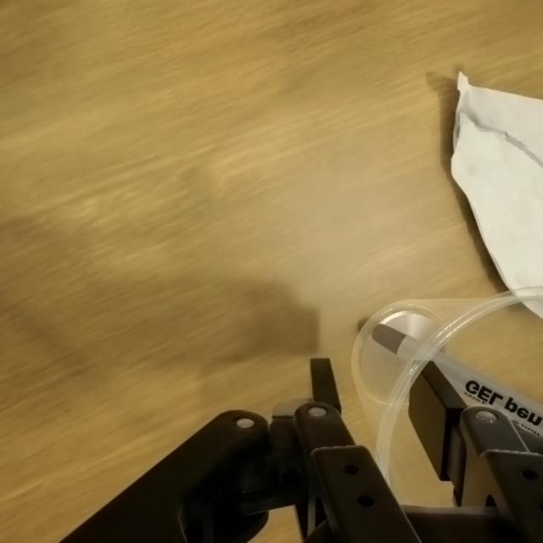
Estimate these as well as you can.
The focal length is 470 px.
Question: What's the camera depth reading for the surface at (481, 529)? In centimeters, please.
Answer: Around 8.5 centimeters.

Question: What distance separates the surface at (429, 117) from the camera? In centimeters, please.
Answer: Around 20.3 centimeters.

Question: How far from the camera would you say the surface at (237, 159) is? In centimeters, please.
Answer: Around 18.8 centimeters.

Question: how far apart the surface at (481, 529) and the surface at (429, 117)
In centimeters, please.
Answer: Around 16.6 centimeters.

